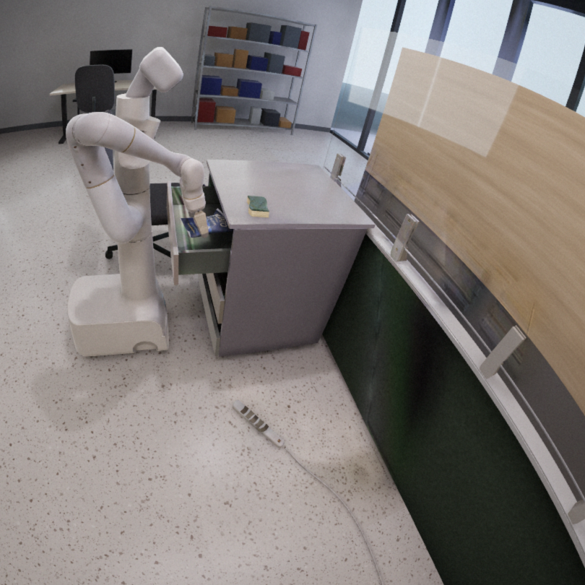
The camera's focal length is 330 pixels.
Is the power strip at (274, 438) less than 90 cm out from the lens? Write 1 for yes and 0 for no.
0

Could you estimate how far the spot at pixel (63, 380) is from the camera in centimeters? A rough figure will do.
134

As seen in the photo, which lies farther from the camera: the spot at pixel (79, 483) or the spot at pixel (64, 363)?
spot at pixel (64, 363)

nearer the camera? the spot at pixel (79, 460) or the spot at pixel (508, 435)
spot at pixel (508, 435)

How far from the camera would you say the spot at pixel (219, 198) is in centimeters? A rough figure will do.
125

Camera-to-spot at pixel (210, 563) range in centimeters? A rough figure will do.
97

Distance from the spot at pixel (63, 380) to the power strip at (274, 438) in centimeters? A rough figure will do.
108

